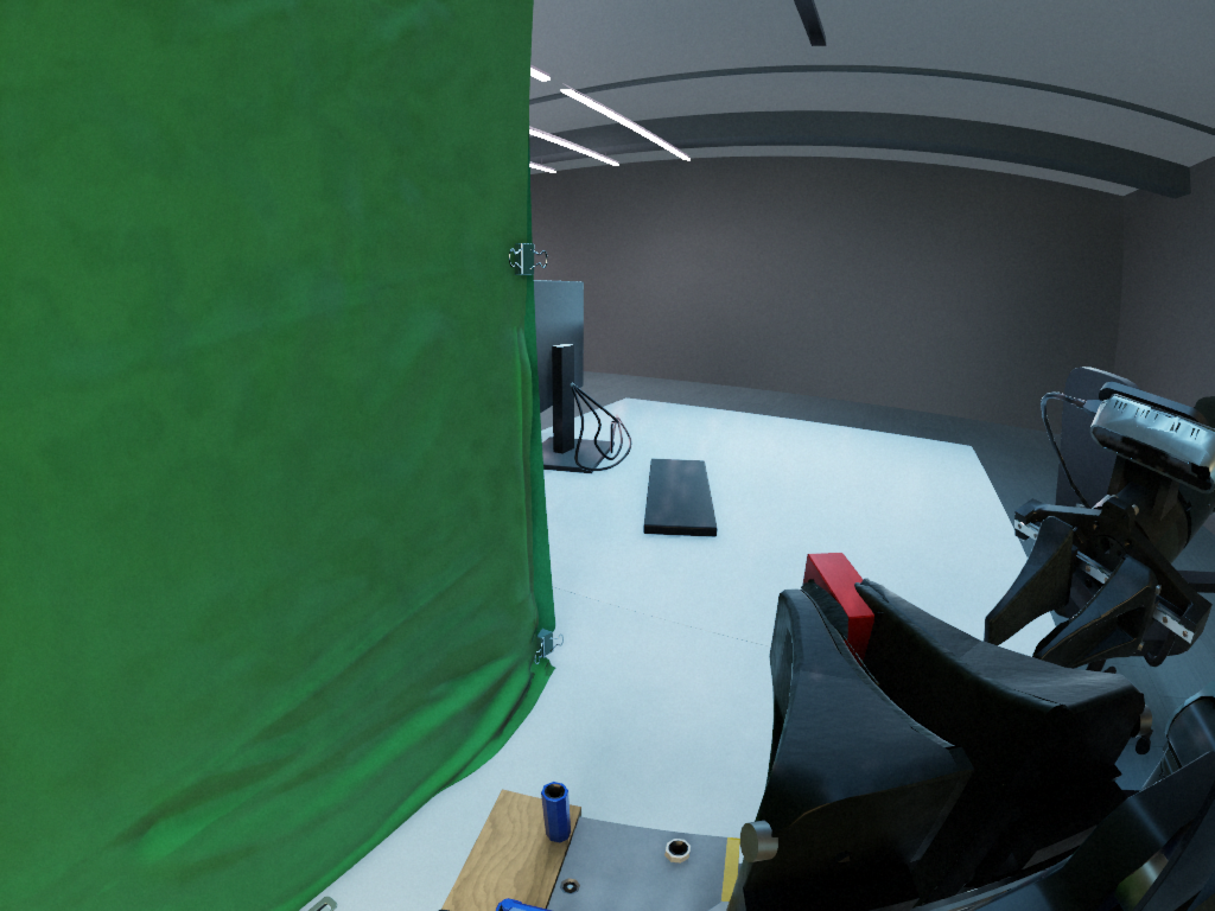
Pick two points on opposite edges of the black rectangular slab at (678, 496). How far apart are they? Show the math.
True size ≈ 13.8 cm
Edge pixels: (646, 496), (711, 498)
Size in pixels = √((711 − 646)² + (498 − 496)²) = 65 px
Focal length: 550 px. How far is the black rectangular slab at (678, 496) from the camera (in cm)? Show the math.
Depth = focal length × true size ÷ size in pixels = 550 × 13.8 ÷ 65 = 116.8 cm
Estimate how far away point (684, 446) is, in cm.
160.4
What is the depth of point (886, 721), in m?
0.061
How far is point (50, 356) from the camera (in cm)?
17.7
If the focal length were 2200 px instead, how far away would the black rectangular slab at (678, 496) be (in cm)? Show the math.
Depth = focal length × true size ÷ size in pixels = 2200 × 13.8 ÷ 65 = 467.1 cm
